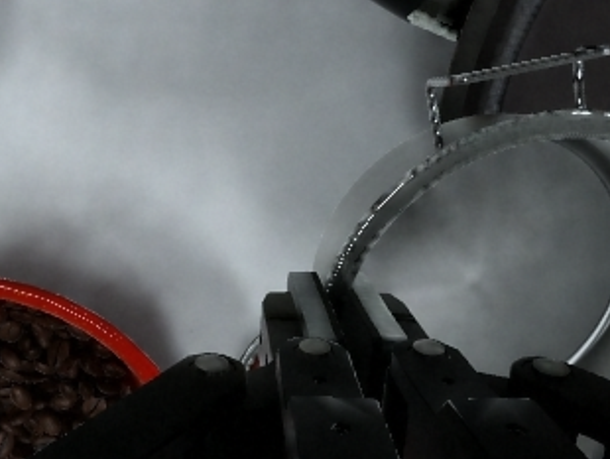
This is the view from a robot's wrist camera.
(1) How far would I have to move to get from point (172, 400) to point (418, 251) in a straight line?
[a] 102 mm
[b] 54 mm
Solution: a
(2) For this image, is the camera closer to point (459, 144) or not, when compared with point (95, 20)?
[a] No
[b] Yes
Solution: b
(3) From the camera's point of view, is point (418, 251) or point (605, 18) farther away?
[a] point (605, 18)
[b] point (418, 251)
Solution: a
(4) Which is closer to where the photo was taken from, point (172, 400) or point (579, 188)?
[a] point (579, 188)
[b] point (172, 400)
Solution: b
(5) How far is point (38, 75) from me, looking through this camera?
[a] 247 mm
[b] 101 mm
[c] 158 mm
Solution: a
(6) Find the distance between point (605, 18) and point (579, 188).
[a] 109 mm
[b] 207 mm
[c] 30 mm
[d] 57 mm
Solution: a
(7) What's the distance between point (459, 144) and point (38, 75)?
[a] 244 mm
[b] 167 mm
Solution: b
